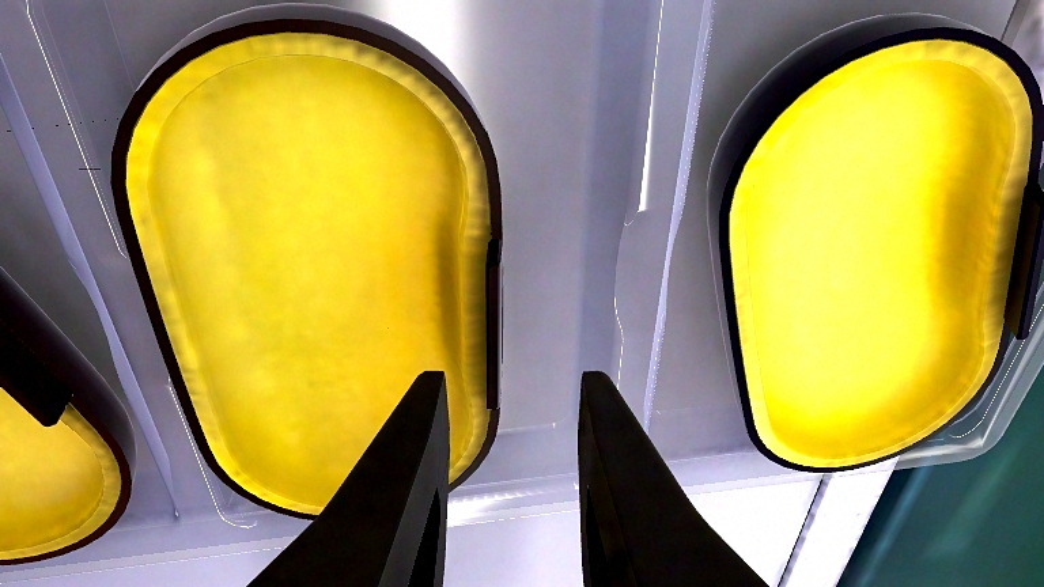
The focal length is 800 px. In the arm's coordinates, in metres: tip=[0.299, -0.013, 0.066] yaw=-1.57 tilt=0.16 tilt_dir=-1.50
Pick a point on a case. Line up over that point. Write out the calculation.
Case: at (282, 222)
Spot straight below the gripper: (490, 289)
Gap right in the picture ≈ -0.029 m
Gap up in the picture ≈ 0.020 m
Picture right, in the arm's axes = (cos(yaw), sin(yaw)) = (cos(-1.57), sin(-1.57)) = (0.001, -1.000)
Picture up, in the arm's axes = (-sin(yaw), cos(yaw)) = (1.000, 0.001)
Move = gap right · picture right + gap up · picture up = -0.029 · (0.001, -1.000) + 0.020 · (1.000, 0.001) = (0.020, 0.029) m
New position = tip + move = (0.299, -0.013) + (0.020, 0.029) = (0.319, 0.016) m
Distance to move = √(0.020² + 0.029²) = 0.035 m
Lined up to begin with (within 0.02 m)? 0.035 ≥ 0.02, so no
